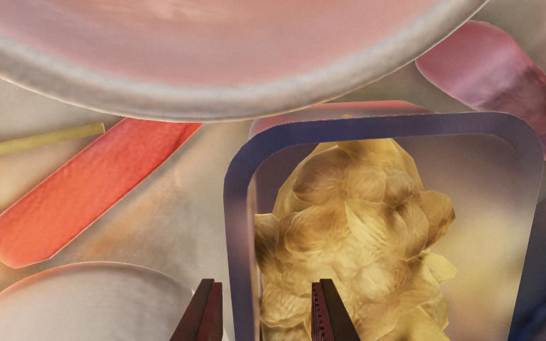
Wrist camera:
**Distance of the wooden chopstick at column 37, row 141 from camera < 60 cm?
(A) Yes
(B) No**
A

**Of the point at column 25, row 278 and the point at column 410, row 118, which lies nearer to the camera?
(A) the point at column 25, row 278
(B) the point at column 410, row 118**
B

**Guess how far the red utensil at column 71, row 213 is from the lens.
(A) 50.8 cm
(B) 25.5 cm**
B

